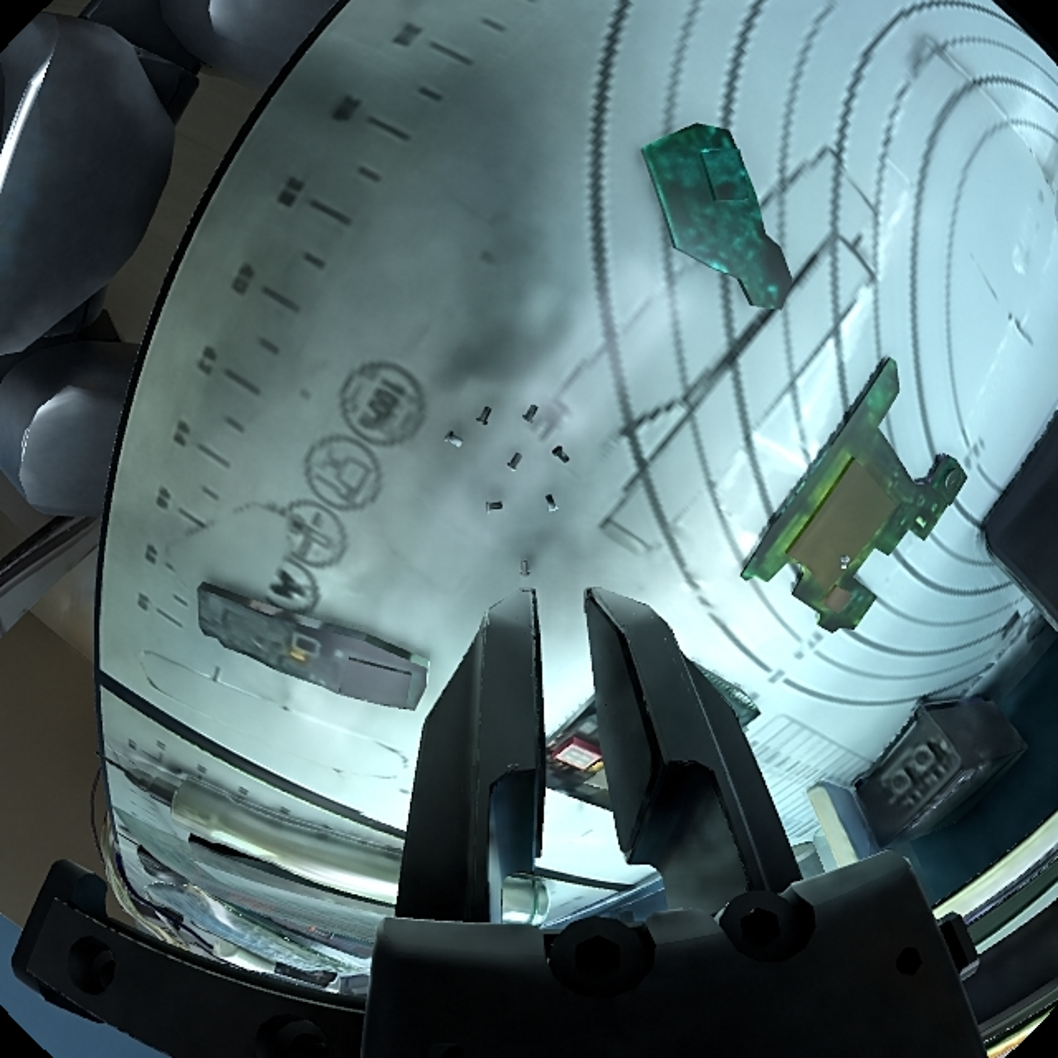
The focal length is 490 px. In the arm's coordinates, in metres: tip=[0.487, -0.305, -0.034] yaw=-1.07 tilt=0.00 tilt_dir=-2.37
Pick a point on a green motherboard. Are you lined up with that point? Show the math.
Green motherboard: at (850, 483)
Where the gripper would land: (555, 566)
Gap right in the image ≈ 0.070 m
Gap up in the image ≈ 0.024 m
Image right, in the arm's axes = (cos(yaw), sin(yaw)) = (cos(-1.07), sin(-1.07)) = (0.480, -0.877)
Image up, in the arm's axes = (-sin(yaw), cos(yaw)) = (0.877, 0.480)
Move = gap right × image right + gap up × image up = 0.070 × (0.480, -0.877) + 0.024 × (0.877, 0.480) = (0.055, -0.050) m
Target = tip + move = (0.487, -0.305) + (0.055, -0.050) = (0.542, -0.355) m
Distance to move = √(0.055² + (-0.050)²) = 0.074 m
Lined up (within 0.02 m)? 0.074 ≥ 0.02, so no
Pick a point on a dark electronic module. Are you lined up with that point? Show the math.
Dark electronic module: at (232, 620)
Where the gripper would land: (555, 566)
Gap right in the image ≈ -0.086 m
Gap up in the image ≈ -0.015 m
Image right, in the arm's axes = (cos(yaw), sin(yaw)) = (cos(-1.07), sin(-1.07)) = (0.480, -0.877)
Image up, in the arm's axes = (-sin(yaw), cos(yaw)) = (0.877, 0.480)
Move = gap right × image right + gap up × image up = -0.086 × (0.480, -0.877) + (-0.015) × (0.877, 0.480) = (-0.054, 0.068) m
Target = tip + move = (0.487, -0.305) + (-0.054, 0.068) = (0.433, -0.237) m
Distance to move = √((-0.054)² + 0.068²) = 0.087 m
Lined up (within 0.02 m)? 0.087 ≥ 0.02, so no
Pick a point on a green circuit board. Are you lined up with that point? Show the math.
Green circuit board: at (713, 222)
Where the gripper would land: (555, 566)
Gap right in the image ≈ 0.028 m
Gap up in the image ≈ 0.076 m
Image right, in the arm's axes = (cos(yaw), sin(yaw)) = (cos(-1.07), sin(-1.07)) = (0.480, -0.877)
Image up, in the arm's axes = (-sin(yaw), cos(yaw)) = (0.877, 0.480)
Move = gap right × image right + gap up × image up = 0.028 × (0.480, -0.877) + 0.076 × (0.877, 0.480) = (0.080, 0.012) m
Target = tip + move = (0.487, -0.305) + (0.080, 0.012) = (0.567, -0.293) m
Distance to move = √(0.080² + 0.012²) = 0.081 m
Lined up (within 0.02 m)? 0.081 ≥ 0.02, so no
